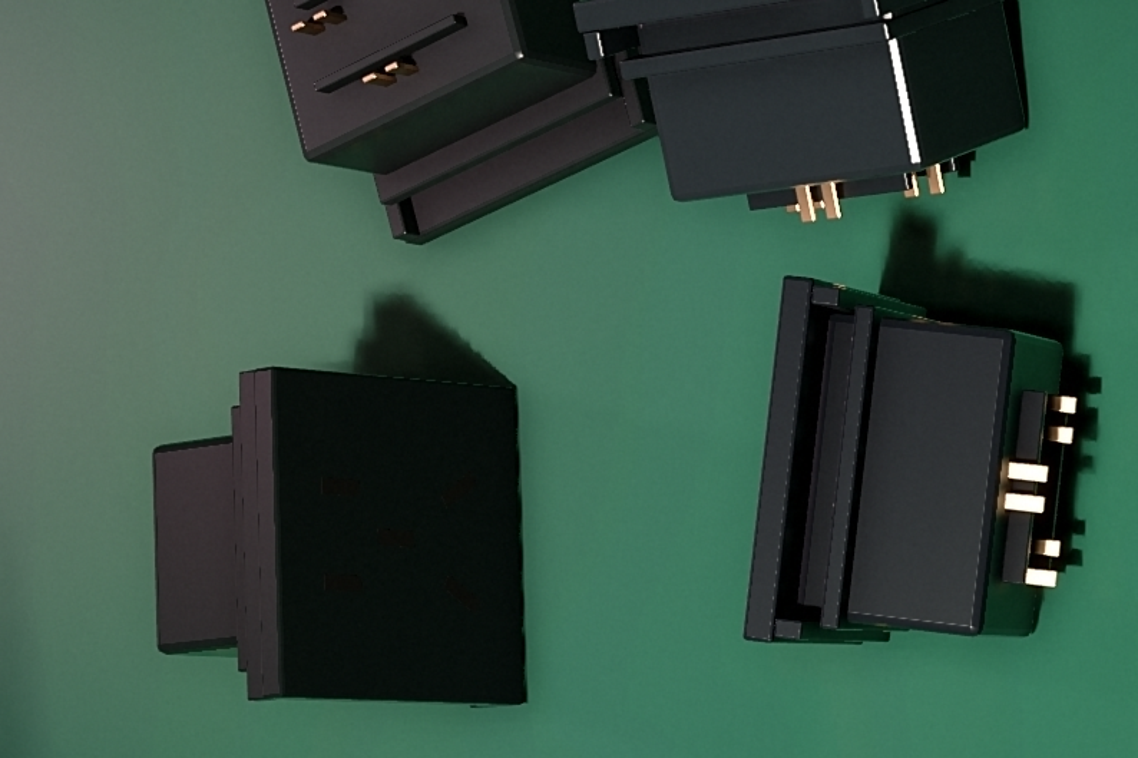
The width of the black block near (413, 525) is 0.049 metres.
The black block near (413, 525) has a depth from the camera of 0.764 metres.
